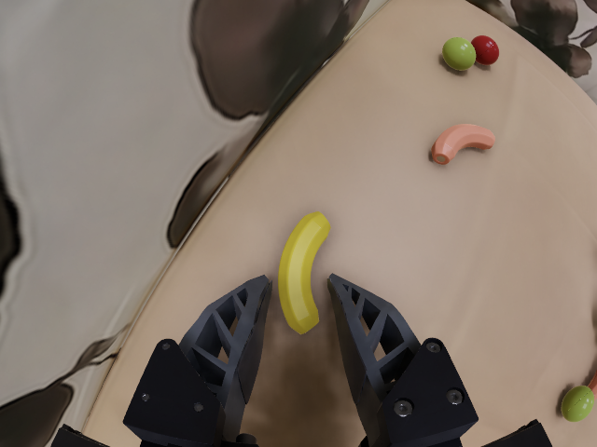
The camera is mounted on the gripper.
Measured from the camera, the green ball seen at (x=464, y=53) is 176 mm away.
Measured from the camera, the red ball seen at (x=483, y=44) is 183 mm away.
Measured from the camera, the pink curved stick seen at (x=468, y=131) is 163 mm away.
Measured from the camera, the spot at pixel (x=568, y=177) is 177 mm away.
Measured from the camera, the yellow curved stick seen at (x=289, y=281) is 134 mm away.
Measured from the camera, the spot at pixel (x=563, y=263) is 153 mm away.
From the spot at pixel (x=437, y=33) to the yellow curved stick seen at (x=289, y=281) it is 306 mm.
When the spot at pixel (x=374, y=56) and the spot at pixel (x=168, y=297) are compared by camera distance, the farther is the spot at pixel (x=374, y=56).
